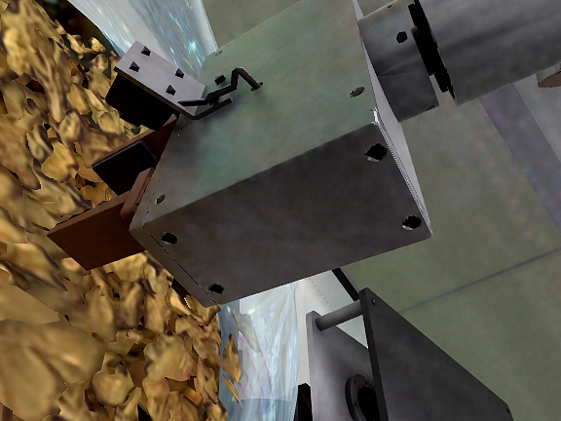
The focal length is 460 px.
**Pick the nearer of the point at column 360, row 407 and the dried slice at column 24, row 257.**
The dried slice at column 24, row 257.

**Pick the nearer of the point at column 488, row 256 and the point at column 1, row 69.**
The point at column 1, row 69.

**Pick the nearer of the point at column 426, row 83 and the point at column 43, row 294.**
The point at column 426, row 83.

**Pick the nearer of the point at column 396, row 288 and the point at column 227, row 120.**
The point at column 227, row 120.

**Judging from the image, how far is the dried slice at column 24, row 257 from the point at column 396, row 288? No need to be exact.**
131 cm.

